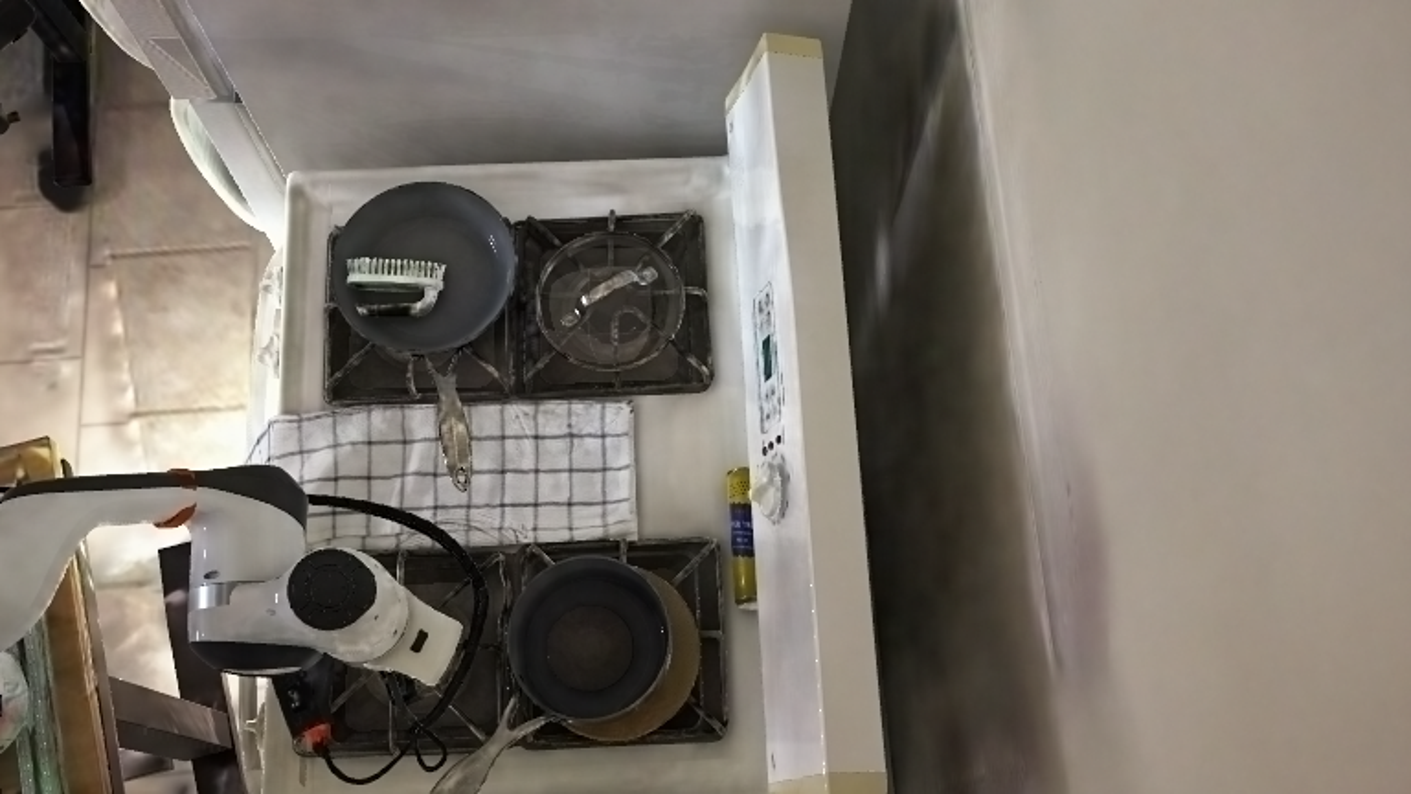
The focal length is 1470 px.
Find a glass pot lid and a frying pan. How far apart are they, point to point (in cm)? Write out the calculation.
Glass pot lid: at (623, 282), depth ≈ 162.1 cm
Frying pan: at (471, 232), depth ≈ 168.6 cm
Difference in the image plane ≈ 18.9 cm
Depth difference = 168.6 - 162.1 = 6.5 cm
Total distance = sqrt(difference in the image plane^2 + depth difference^2) = sqrt(18.9^2 + 6.5^2) = 20.0 cm
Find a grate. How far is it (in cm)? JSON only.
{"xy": [485, 565], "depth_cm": 156.3}
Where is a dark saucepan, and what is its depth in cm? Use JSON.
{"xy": [651, 657], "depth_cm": 153.3}
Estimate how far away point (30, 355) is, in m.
2.634
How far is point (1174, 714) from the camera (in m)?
1.019
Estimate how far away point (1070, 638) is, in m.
1.274
